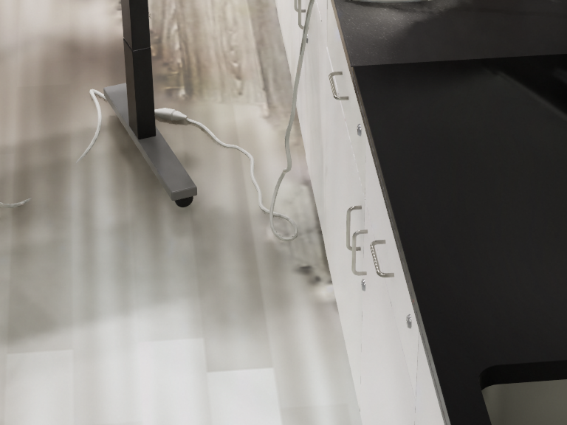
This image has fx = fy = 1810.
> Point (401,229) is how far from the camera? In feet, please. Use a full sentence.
In camera coordinates, point (401,229) has a depth of 10.2ft.
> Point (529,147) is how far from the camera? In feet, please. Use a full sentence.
In camera coordinates, point (529,147) has a depth of 10.9ft.
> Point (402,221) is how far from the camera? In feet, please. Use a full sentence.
In camera coordinates, point (402,221) has a depth of 10.3ft.
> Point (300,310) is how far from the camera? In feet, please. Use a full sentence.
In camera coordinates, point (300,310) has a depth of 14.0ft.
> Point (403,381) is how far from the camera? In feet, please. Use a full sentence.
In camera coordinates, point (403,381) has a depth of 10.4ft.
